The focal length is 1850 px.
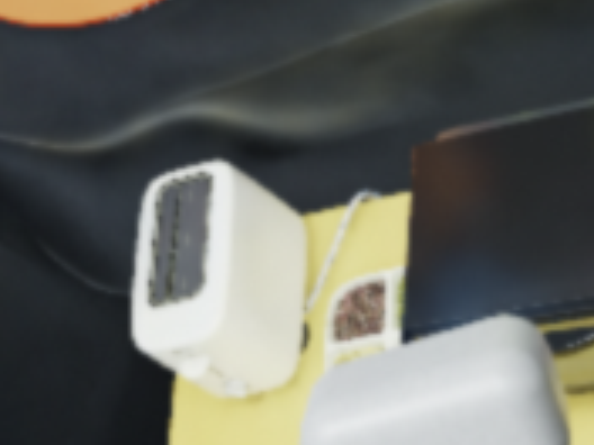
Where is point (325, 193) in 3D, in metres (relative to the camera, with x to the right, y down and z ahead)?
(0.038, -0.038, 2.446)

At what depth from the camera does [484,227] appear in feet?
5.967

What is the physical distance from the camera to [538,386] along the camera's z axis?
1052 mm

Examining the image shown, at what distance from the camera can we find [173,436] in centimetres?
219.3

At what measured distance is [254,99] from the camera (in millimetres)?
2165

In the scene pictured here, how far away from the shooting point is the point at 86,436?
2.545m

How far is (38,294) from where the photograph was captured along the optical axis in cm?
242.3

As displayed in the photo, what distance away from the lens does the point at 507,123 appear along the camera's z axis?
187.3 cm

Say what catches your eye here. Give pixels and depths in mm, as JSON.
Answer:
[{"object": "white toaster", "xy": [234, 251], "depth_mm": 2051}, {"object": "white divided tray", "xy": [389, 328], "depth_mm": 2063}]

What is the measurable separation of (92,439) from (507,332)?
5.051ft

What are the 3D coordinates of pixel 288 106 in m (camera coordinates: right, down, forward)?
(-0.009, -0.136, 2.188)

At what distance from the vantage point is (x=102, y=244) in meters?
2.372
